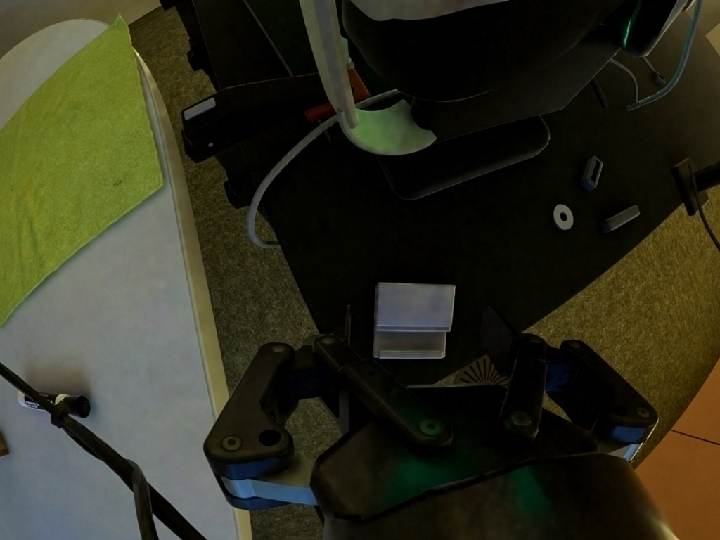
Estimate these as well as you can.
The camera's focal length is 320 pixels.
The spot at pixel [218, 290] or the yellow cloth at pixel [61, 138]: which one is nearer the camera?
The yellow cloth at pixel [61, 138] is nearer the lens.
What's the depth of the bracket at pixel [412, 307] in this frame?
16.8 centimeters from the camera.
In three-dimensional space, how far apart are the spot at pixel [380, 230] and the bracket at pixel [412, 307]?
~5.3 centimeters
